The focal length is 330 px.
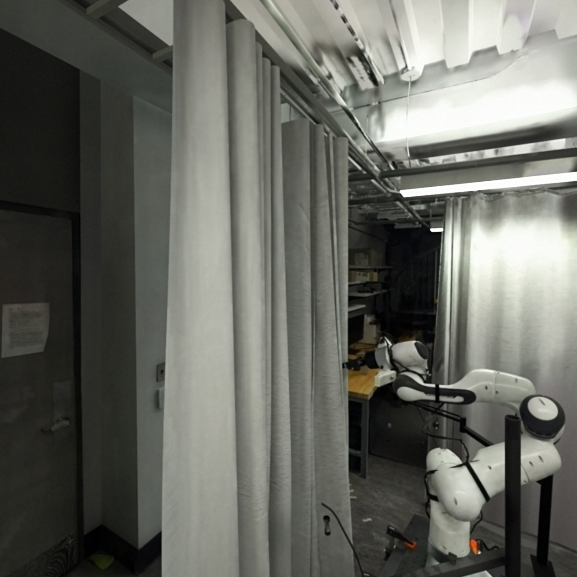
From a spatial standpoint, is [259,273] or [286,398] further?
[286,398]

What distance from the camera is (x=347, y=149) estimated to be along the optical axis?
55.07 inches

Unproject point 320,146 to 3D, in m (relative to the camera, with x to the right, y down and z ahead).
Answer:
(0.126, -0.559, 1.283)

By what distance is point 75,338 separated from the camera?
1976 millimetres

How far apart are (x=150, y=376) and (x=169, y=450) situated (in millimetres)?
1553

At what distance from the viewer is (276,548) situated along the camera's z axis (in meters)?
0.956

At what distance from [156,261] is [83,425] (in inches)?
44.53

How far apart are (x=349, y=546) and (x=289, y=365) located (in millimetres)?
740

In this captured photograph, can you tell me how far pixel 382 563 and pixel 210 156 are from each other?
260.1 cm

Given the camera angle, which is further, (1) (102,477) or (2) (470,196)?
(2) (470,196)

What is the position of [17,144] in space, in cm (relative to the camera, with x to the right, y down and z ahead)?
(-140.4, -74.3, 167.6)

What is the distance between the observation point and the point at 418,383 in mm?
1143

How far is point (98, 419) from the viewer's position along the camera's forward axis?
6.929 feet

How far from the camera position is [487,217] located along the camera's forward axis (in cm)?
238.9

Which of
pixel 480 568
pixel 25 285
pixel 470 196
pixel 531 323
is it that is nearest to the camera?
pixel 480 568

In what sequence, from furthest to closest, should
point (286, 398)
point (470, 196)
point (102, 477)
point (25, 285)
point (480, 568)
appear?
point (470, 196) → point (102, 477) → point (25, 285) → point (286, 398) → point (480, 568)

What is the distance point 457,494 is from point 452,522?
0.515 feet

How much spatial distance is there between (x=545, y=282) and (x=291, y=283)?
2.041 m

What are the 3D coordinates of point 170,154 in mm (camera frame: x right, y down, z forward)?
(-750, -853, 2064)

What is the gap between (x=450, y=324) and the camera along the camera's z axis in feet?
8.498

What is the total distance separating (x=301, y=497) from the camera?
1.221 m

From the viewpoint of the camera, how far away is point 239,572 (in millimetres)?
800
